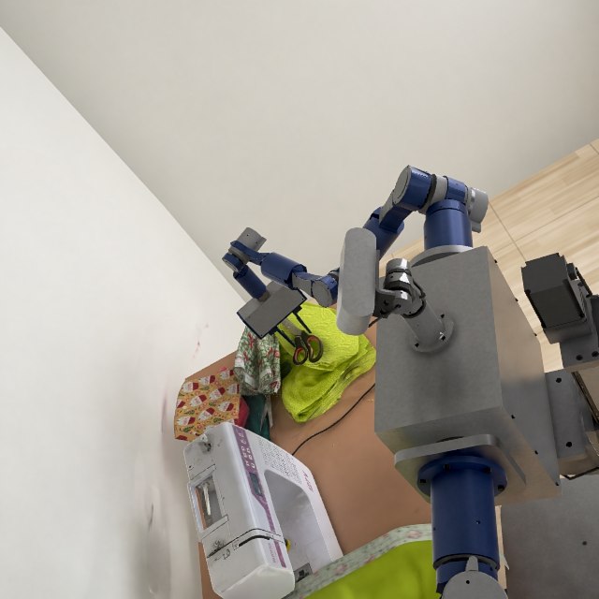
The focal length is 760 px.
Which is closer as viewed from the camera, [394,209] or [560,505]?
[394,209]

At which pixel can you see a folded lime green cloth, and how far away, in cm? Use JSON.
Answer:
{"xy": [314, 387], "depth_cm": 188.9}

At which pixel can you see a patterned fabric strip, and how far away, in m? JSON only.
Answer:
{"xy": [341, 564], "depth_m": 1.489}

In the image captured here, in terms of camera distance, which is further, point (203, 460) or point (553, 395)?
point (203, 460)

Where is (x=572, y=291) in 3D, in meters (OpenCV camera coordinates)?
(0.343, -0.010, 0.959)

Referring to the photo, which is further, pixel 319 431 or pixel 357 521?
pixel 319 431

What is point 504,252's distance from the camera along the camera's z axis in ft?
9.61

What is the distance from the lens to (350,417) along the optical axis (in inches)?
71.11

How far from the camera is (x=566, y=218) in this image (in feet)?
9.43

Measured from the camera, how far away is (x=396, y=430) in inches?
40.13

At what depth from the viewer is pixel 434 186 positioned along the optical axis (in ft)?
4.38

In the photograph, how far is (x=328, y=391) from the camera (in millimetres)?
1876

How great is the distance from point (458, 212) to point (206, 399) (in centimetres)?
95.0

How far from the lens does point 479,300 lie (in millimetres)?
1073

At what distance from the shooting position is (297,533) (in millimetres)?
1581

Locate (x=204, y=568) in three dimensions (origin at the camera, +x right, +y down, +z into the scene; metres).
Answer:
(-0.218, 0.618, 1.756)

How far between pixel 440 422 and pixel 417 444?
0.06 m

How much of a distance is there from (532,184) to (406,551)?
200.4 centimetres

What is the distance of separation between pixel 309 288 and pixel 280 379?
425mm
